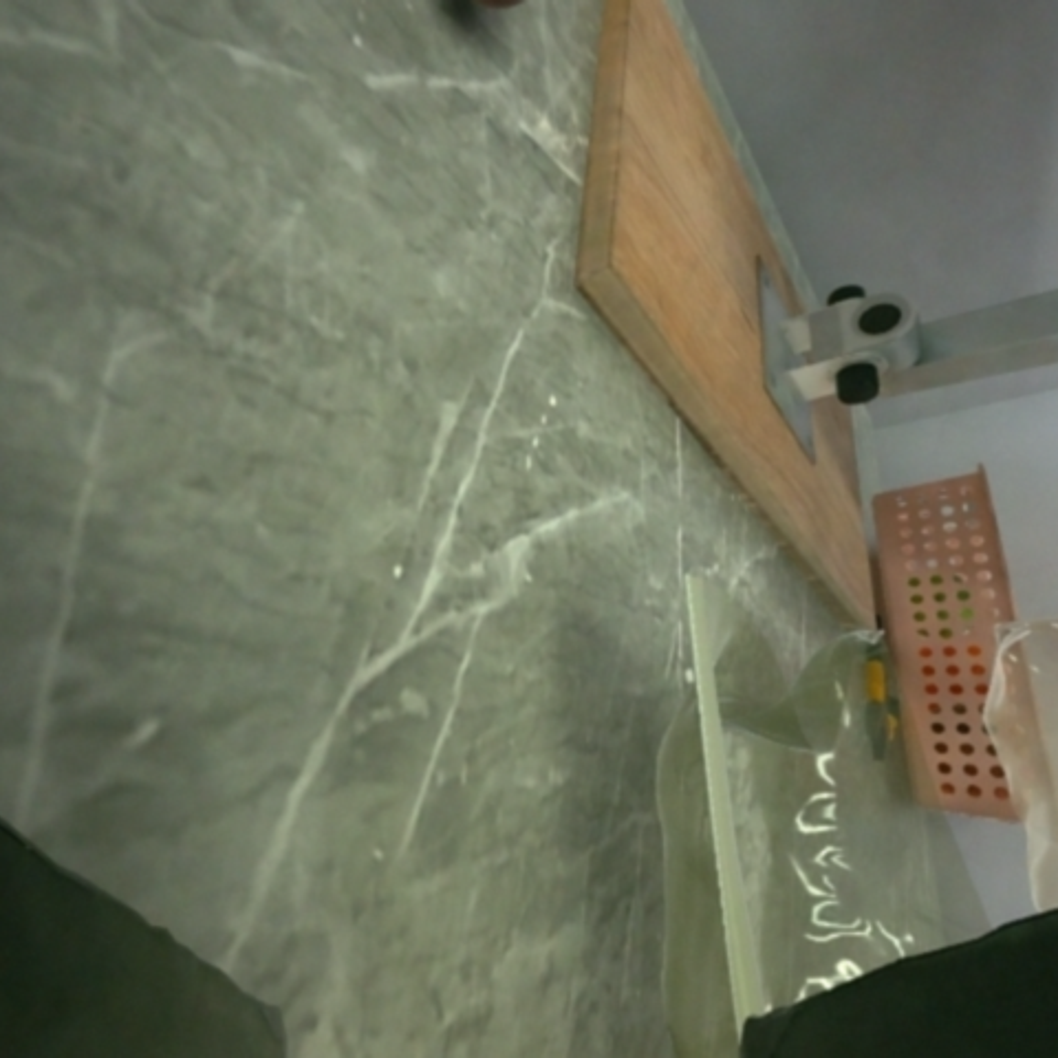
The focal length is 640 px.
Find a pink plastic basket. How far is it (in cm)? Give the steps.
Pixel: (907, 651)
Edge pixels: (933, 480), (981, 817)
Size in pixels = √((981 - 933)² + (817 - 480)²) = 340 px
True size ≈ 26.8 cm
Depth = focal length · true size / size in pixels = 640 · 26.8 / 340 = 50.4 cm
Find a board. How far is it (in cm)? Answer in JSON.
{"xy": [695, 206], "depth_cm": 31.6}
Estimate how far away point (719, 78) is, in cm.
46.9
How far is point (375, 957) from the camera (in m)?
0.124
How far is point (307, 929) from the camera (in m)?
0.114
